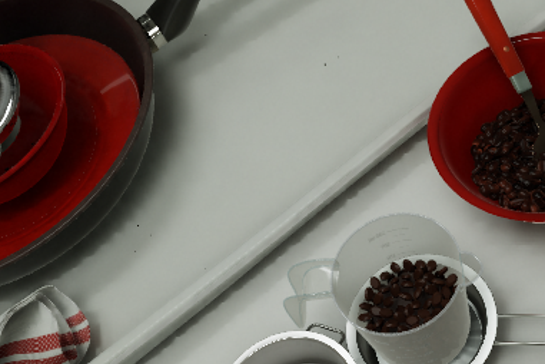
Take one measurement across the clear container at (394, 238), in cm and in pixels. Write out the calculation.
Real span: about 9.8 cm
Edges: (328, 258), (470, 316)
Apparent span = sqrt((470 - 328)^2 + (316 - 258)^2) = 153 px
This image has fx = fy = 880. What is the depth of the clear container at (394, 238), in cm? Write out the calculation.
Distance from the camera = focal length * real span / apparent span = 880 * 9.8 / 153 = 56.4 cm
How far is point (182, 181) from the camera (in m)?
0.72
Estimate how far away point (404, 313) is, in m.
0.57
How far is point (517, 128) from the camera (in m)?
0.67
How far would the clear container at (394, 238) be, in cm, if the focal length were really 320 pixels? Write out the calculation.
Distance from the camera = focal length * real span / apparent span = 320 * 9.8 / 153 = 20.5 cm
